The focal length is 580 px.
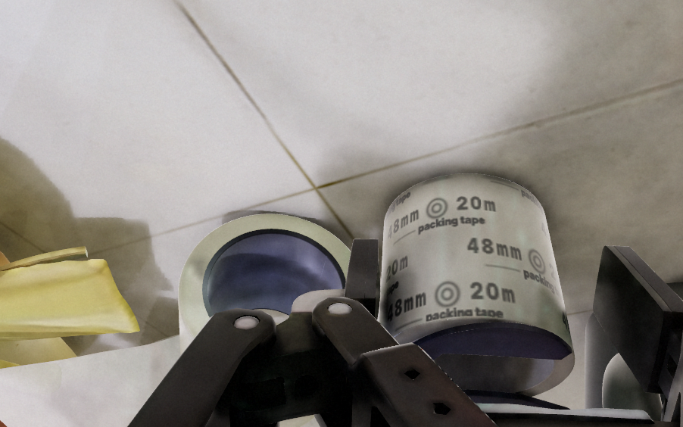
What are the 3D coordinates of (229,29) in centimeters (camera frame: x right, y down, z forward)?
(-2.7, -4.4, 14.0)

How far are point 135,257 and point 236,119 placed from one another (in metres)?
0.085

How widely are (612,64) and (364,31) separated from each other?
0.062 meters

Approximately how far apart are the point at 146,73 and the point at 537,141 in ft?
0.353

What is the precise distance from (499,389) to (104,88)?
141mm

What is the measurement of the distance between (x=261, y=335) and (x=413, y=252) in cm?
6.2

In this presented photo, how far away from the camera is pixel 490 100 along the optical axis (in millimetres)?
152

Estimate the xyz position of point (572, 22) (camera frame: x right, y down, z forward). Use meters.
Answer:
(0.053, -0.044, 0.133)

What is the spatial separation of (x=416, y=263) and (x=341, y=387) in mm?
48

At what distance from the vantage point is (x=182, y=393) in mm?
95

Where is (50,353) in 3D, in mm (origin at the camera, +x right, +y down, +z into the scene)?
(-123, 59, 249)

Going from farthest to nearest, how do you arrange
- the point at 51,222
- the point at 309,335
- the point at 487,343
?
the point at 51,222 > the point at 487,343 > the point at 309,335

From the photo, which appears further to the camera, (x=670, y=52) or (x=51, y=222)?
(x=51, y=222)

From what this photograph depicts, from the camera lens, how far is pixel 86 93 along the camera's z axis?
0.520 ft

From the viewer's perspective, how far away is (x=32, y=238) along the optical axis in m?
0.213

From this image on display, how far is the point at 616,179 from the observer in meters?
0.172

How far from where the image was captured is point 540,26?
0.135 metres

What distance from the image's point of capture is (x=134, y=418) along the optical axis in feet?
0.296

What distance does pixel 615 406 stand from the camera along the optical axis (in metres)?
0.152

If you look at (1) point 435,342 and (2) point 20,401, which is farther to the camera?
(2) point 20,401

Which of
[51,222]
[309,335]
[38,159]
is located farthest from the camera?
[51,222]

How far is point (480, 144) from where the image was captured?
16.5 centimetres

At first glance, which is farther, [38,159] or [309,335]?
[38,159]
